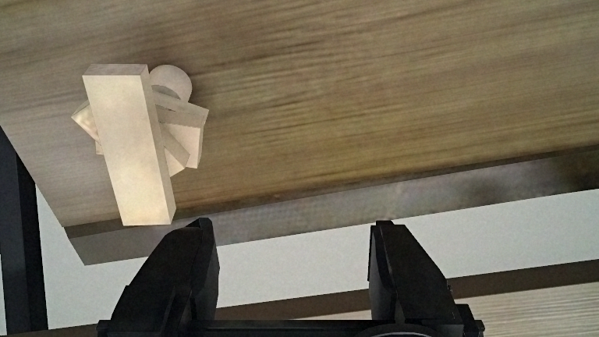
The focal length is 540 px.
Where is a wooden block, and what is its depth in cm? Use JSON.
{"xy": [192, 136], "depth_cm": 31.2}
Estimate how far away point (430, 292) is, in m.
0.138
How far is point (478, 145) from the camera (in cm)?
38.3
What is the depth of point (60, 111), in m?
0.372
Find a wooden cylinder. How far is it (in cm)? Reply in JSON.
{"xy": [175, 83], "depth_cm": 33.6}
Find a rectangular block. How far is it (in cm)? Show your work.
Pixel: (118, 119)
Opposite edges: (102, 150), (162, 137)
Size in pixels = sqrt((162 - 102)^2 + (150 - 137)^2) = 61 px
True size ≈ 3.1 cm
Depth = focal length * true size / size in pixels = 540 * 3.1 / 61 = 27.4 cm
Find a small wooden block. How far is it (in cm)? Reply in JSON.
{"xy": [172, 153], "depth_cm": 30.3}
